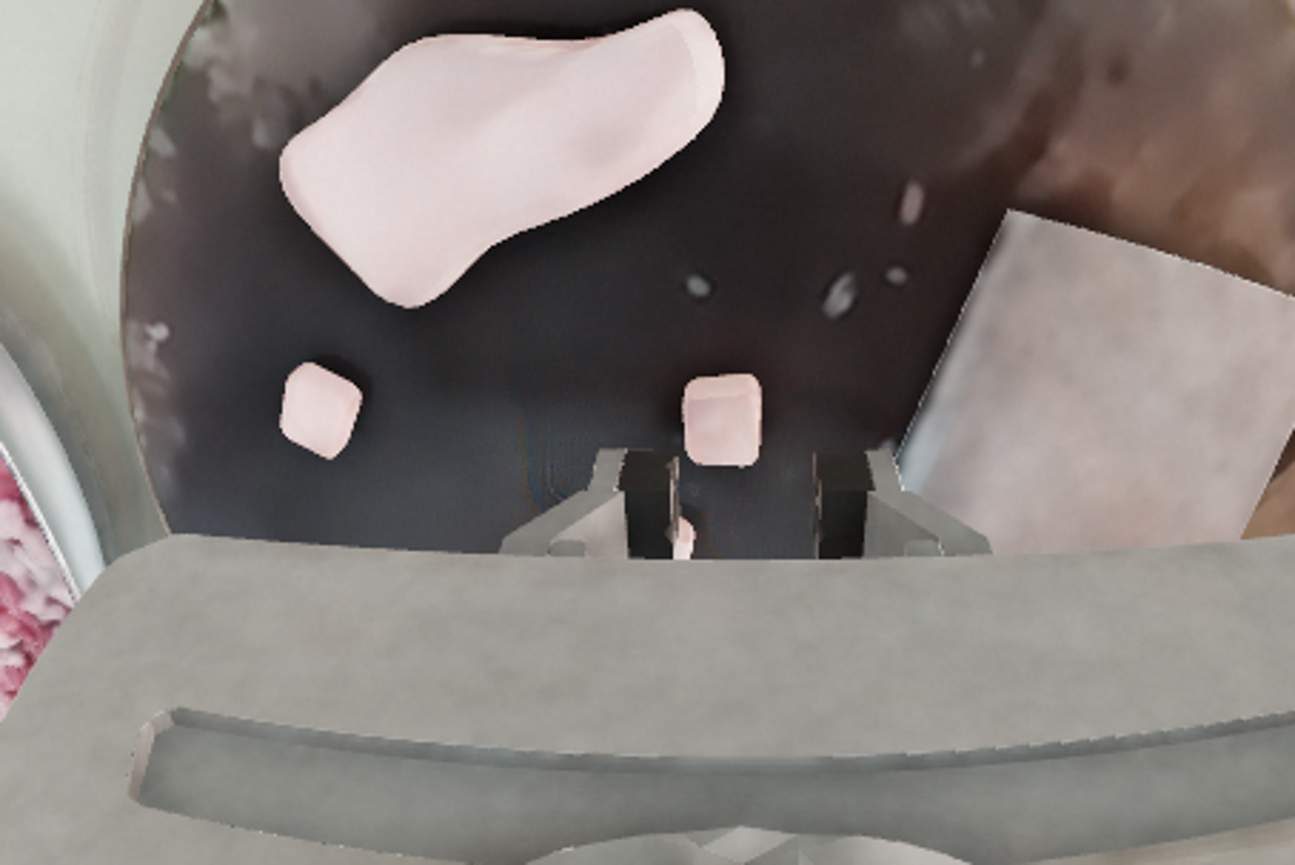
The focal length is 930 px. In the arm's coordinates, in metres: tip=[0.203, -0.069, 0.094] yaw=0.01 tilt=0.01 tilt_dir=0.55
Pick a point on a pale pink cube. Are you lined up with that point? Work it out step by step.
Pale pink cube: pixel (723, 418)
Going straight down, the gripper lands at: (745, 451)
Error right in the picture ~ -0.004 m
Error up in the picture ~ 0.008 m
Picture right, in the arm's axes = (cos(yaw), sin(yaw)) = (cos(0.01), sin(0.01)) = (1.000, 0.010)
Picture up, in the arm's axes = (-sin(yaw), cos(yaw)) = (-0.010, 1.000)
Move = error right * picture right + error up * picture up = -0.004 * (1.000, 0.010) + 0.008 * (-0.010, 1.000) = (-0.004, 0.008) m
Target = tip + move = (0.203, -0.069) + (-0.004, 0.008) = (0.199, -0.061) m
Distance to move = sqrt((-0.004)**2 + 0.008**2) = 0.009 m
Lined up (within 0.02 m)? 0.009 < 0.02, so yes
